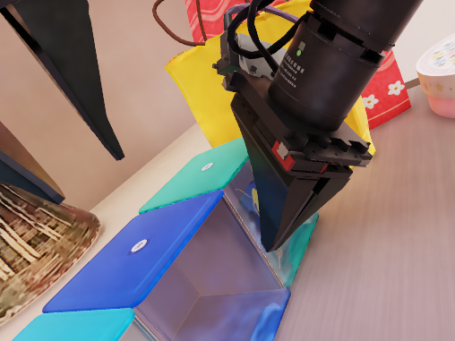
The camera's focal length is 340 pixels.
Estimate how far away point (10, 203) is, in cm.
51.8
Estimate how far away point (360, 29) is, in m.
0.185
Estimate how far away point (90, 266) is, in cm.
28.0
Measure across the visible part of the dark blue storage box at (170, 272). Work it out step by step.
Actual size ≈ 16.3 cm
Endpoints: (111, 239), (276, 332)
Size in the image = √((276 − 111)² + (332 − 239)²) = 189 px
